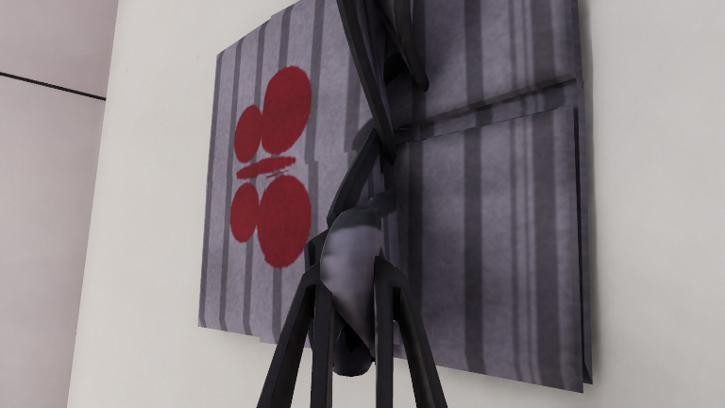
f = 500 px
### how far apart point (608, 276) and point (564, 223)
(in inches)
around 0.8in

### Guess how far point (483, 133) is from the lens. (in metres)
around 0.170m

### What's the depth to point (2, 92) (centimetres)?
around 48.8cm

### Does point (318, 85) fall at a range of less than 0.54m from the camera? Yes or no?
yes

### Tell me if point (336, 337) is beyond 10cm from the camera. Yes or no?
yes

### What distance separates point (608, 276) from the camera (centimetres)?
around 14.4cm

